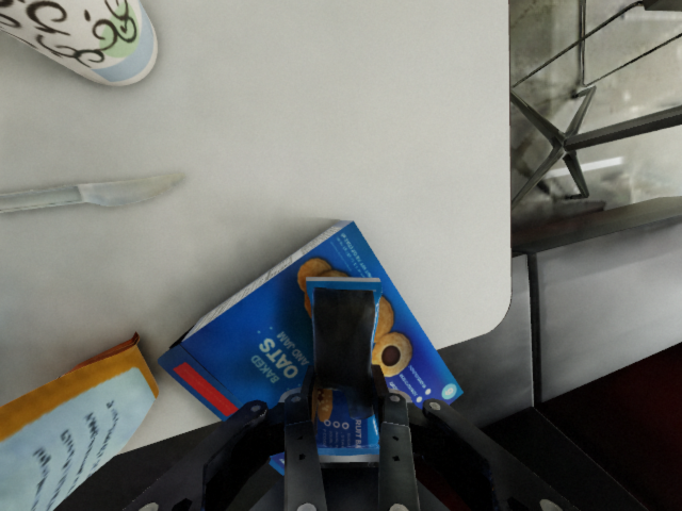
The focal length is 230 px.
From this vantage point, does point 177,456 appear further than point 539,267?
No

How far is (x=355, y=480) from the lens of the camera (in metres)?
0.079

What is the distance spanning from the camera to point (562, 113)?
114.4 cm

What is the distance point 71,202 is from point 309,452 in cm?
21.2

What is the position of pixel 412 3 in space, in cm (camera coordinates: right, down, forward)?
(5.9, -20.8, 18.6)

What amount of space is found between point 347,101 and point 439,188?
0.376ft

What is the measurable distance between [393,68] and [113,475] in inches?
31.18

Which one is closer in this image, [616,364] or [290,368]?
[290,368]

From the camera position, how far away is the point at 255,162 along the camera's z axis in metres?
0.177

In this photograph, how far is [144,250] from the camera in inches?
6.65

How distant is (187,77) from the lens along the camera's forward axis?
15.8 centimetres

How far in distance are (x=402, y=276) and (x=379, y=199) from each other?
0.079 meters

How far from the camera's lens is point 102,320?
17.0 centimetres

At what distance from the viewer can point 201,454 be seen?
85 mm

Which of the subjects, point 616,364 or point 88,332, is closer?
point 88,332

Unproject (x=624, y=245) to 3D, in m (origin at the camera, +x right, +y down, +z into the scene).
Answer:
(0.847, -0.030, 0.671)

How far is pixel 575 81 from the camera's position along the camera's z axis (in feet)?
3.721
